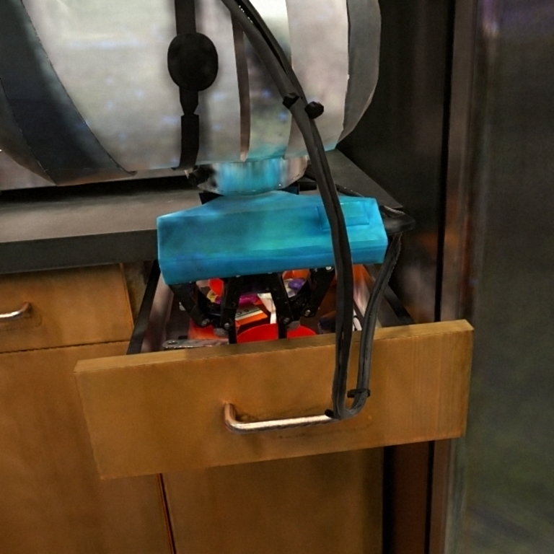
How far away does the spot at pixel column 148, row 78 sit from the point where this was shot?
22 centimeters.

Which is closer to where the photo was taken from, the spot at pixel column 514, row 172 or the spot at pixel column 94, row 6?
The spot at pixel column 94, row 6.

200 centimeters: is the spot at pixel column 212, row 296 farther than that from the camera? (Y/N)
N.

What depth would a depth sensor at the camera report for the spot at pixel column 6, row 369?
74 centimeters.

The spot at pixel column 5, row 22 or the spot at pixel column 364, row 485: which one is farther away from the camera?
The spot at pixel column 364, row 485.

